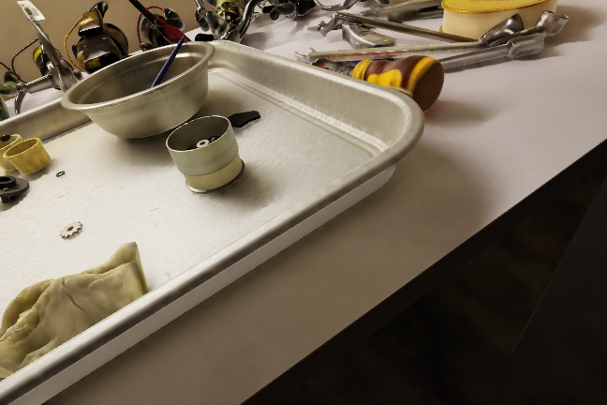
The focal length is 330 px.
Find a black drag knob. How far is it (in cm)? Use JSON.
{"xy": [1, 187], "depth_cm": 24.7}
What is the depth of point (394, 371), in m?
0.778
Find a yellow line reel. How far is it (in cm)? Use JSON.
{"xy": [59, 67], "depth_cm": 40.5}
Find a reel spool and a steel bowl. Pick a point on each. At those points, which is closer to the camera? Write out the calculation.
Reel spool: pixel (190, 147), depth ≈ 21.3 cm
Steel bowl: pixel (185, 89), depth ≈ 25.7 cm
Depths: 21.3 < 25.7
Closer: reel spool
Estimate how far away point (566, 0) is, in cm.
30.4
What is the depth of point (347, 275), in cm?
13.8
